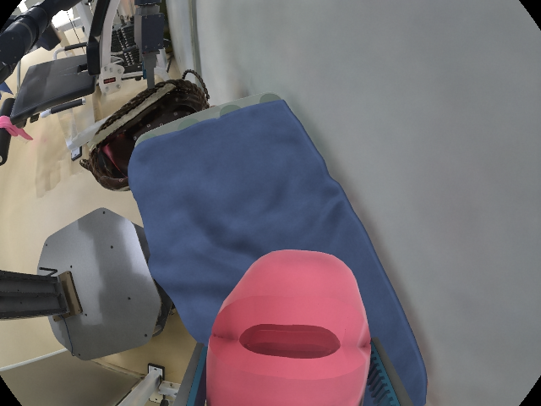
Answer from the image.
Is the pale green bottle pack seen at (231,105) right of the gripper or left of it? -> Left.
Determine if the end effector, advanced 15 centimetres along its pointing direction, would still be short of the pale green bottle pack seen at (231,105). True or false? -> True.
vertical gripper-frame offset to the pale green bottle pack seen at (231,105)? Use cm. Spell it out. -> Up by fifteen centimetres.
